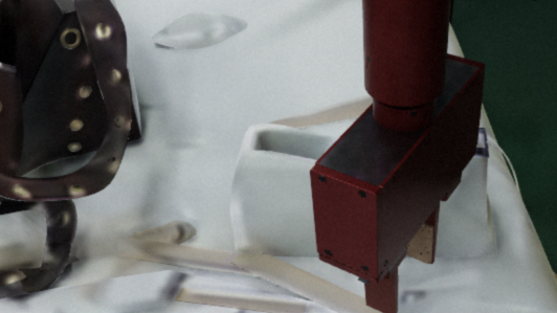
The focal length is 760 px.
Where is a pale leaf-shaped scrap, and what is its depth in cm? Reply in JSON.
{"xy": [184, 28], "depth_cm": 94.3}
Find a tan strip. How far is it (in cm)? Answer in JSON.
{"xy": [294, 277], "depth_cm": 64.2}
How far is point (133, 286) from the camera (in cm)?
64.7
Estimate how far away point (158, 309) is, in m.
0.627
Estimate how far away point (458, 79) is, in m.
0.478
